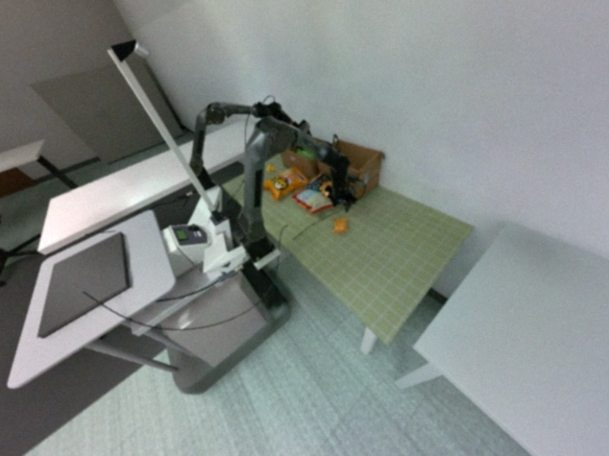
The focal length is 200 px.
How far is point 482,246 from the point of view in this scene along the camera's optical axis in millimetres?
832

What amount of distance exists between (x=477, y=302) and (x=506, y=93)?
57.9cm

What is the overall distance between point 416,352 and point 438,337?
0.772m

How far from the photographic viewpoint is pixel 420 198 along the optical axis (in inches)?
36.55

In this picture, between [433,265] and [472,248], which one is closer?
[433,265]

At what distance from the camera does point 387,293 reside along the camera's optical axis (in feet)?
2.205

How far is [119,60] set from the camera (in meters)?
0.476

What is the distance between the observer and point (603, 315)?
1.532 feet

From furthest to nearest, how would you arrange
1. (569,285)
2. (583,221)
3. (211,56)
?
1. (211,56)
2. (583,221)
3. (569,285)

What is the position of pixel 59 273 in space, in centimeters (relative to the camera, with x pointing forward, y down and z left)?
(70.6, 15.9, 86.4)

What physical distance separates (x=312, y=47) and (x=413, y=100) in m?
0.547

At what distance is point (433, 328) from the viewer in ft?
1.643

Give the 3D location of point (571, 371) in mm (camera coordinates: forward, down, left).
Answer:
(413, 300, -561)

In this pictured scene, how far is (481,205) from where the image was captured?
74.8 centimetres

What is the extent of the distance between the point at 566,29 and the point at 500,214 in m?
0.503

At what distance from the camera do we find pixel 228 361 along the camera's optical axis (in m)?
1.037

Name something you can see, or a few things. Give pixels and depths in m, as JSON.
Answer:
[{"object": "orange snack bag", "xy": [290, 183], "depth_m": 1.085}]

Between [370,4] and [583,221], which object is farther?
[370,4]
